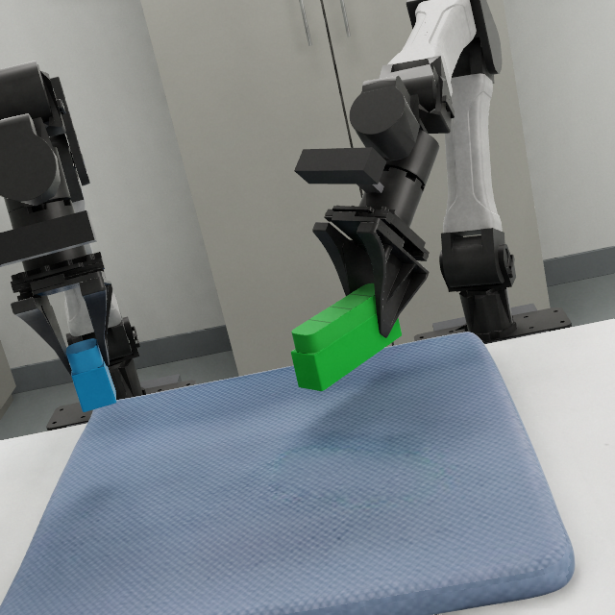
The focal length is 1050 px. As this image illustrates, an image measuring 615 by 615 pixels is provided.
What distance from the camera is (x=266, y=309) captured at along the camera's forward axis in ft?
9.62

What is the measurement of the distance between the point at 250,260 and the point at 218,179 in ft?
0.79

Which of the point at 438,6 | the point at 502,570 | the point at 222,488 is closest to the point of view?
the point at 502,570

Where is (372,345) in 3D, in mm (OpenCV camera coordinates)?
(65, 38, 1056)

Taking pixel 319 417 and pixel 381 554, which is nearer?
pixel 381 554

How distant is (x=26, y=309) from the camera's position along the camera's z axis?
900 millimetres

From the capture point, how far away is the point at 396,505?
84.6 centimetres

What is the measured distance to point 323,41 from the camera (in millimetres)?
2686

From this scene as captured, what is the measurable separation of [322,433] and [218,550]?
0.627 feet

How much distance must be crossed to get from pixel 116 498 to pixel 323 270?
1.96 m

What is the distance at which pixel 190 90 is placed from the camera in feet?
8.96

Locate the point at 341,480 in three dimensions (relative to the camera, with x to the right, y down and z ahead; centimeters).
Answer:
(2.9, 14.9, 90.4)

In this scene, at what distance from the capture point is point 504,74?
106.60 inches

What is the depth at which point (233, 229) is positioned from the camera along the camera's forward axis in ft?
9.37

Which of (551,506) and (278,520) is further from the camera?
(278,520)

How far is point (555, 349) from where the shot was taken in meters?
1.11

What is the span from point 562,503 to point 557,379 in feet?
0.75
